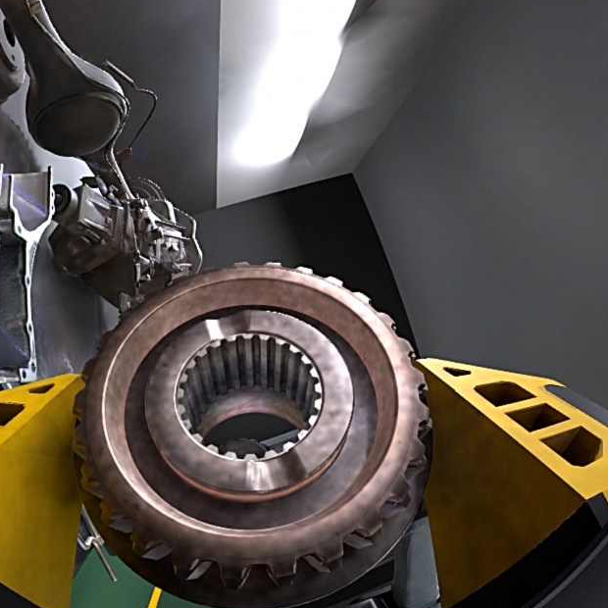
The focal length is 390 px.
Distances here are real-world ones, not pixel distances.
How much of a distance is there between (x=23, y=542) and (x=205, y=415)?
0.06 meters

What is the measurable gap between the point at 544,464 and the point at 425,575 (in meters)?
0.52

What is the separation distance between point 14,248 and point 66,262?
39.3 centimetres

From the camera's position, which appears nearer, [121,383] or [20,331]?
[121,383]

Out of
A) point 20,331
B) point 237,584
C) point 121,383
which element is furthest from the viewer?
point 20,331

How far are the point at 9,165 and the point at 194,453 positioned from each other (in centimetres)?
79.7

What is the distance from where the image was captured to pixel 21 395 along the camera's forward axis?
0.07 meters

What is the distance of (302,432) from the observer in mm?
70

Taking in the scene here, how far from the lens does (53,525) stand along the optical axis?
0.06m

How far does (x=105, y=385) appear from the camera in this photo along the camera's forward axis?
0.07 metres

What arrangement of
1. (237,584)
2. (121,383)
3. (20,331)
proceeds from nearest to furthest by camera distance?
(237,584) < (121,383) < (20,331)

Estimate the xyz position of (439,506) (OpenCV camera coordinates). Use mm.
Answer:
(34, 48, 82)

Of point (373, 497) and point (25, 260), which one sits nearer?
point (373, 497)

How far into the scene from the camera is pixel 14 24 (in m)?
0.36

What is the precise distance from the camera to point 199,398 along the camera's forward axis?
8.7cm

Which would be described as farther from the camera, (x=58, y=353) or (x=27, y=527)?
(x=58, y=353)

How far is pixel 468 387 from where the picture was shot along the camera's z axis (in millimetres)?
79

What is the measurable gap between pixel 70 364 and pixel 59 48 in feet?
1.99

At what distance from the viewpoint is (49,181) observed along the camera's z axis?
429 millimetres

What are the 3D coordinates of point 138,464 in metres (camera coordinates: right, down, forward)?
(-0.031, 0.032, 0.067)

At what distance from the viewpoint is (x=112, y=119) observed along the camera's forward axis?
676mm

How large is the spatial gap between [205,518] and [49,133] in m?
0.82

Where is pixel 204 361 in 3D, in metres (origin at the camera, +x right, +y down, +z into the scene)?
(-0.021, 0.012, 0.080)
